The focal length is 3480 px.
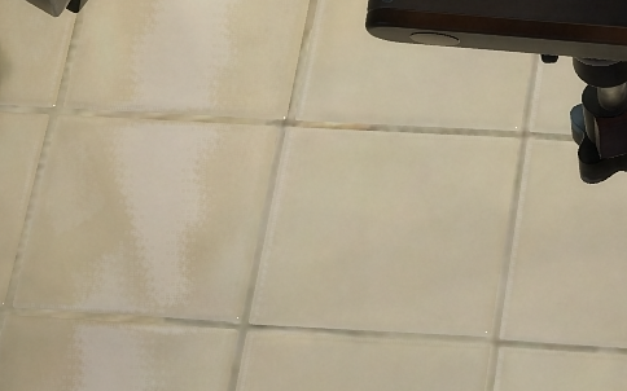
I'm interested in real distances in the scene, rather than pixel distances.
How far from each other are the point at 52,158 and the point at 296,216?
12.1 centimetres

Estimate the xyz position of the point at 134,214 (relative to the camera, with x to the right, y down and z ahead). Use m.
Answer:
(-0.082, 0.009, 1.593)

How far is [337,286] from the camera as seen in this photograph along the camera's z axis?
1557 mm

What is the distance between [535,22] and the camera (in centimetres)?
128.1

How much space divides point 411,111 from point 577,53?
12.42 inches

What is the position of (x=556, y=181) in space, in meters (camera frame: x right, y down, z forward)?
(0.110, -0.006, 1.575)

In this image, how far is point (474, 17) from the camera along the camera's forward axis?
4.217 ft

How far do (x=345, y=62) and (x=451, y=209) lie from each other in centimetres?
9.9

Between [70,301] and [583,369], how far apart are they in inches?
9.25

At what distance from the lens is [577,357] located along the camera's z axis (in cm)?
152.1

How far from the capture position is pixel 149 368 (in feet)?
5.066

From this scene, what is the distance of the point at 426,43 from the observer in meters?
1.308

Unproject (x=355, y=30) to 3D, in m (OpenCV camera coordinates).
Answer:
(0.020, -0.078, 1.638)

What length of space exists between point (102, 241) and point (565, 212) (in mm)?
211

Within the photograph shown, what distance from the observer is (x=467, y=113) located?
5.260 feet

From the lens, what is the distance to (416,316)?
154.3 cm

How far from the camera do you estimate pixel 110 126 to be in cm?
162.3
